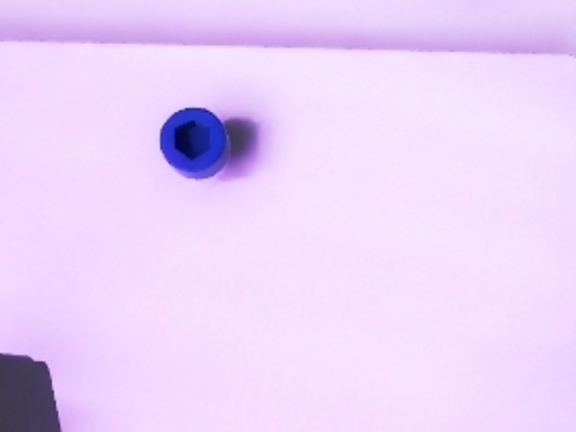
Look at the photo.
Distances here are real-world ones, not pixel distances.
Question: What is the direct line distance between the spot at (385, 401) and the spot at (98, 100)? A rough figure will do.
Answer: My estimate is 3 inches.

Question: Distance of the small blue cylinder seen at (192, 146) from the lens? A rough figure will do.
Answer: Close to 9 inches.

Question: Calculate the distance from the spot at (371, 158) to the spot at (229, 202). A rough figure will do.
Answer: 1 inch

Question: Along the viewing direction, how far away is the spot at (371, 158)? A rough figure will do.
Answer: Depth: 9 inches.

